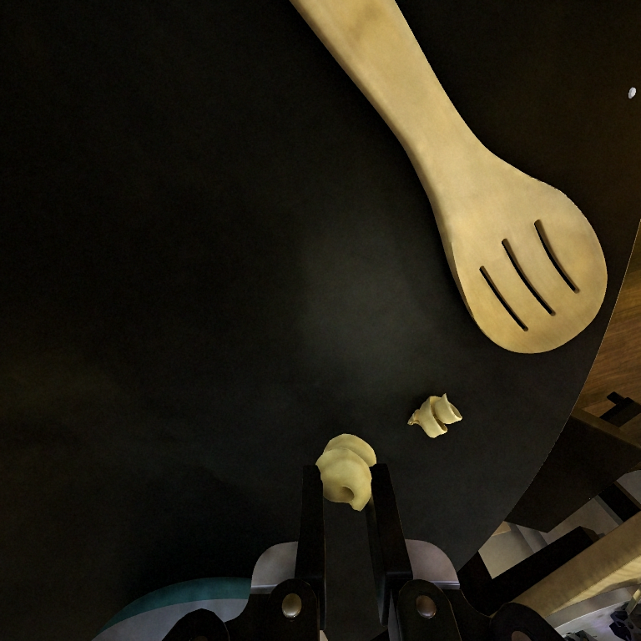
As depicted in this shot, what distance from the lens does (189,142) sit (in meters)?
0.111

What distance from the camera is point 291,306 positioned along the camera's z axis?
0.145m

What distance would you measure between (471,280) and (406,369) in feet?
0.192

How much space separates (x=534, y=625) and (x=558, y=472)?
4.282 ft

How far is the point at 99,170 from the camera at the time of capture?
0.112 metres

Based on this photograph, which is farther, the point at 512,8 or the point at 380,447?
the point at 380,447

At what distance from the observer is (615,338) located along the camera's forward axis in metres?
1.195

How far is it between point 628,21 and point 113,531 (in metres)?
0.361

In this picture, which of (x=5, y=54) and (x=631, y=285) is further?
(x=631, y=285)

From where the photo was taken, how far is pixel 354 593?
0.284 metres

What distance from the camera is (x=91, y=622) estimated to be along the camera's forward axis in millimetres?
255

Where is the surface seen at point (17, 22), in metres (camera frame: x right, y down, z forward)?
(-0.091, -0.089, 0.092)

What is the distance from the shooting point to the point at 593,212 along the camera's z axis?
0.460 ft

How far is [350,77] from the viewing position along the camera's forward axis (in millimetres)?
104

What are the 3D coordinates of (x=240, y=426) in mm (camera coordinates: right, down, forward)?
(-45, 61, 175)

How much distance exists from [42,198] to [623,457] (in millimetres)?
1530

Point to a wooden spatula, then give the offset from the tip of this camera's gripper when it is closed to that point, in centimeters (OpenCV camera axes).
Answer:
(492,211), offset (6.0, -10.5, 0.9)

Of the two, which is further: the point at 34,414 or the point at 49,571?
the point at 49,571
